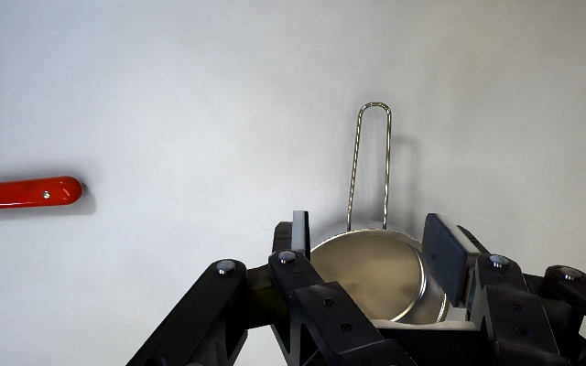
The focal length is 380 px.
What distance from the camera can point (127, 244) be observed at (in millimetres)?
248

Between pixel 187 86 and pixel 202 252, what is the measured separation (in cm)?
10.7

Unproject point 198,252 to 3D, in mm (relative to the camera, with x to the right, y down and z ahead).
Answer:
(-62, 45, 249)

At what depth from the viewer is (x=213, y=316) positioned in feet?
0.306

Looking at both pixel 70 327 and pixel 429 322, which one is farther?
pixel 70 327

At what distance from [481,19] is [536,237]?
139 millimetres

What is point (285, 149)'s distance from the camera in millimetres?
225

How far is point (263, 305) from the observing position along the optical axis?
4.49 inches

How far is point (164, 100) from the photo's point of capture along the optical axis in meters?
0.217

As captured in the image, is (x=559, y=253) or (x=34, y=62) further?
(x=559, y=253)

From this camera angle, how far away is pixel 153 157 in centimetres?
22.8

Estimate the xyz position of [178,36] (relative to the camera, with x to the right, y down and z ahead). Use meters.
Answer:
(-0.062, -0.080, 0.205)

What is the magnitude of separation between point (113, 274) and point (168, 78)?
13.8 cm

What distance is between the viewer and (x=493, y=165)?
0.740 ft

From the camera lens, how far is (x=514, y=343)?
79 millimetres

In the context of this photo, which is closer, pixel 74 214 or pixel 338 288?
pixel 338 288

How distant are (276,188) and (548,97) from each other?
0.534 feet
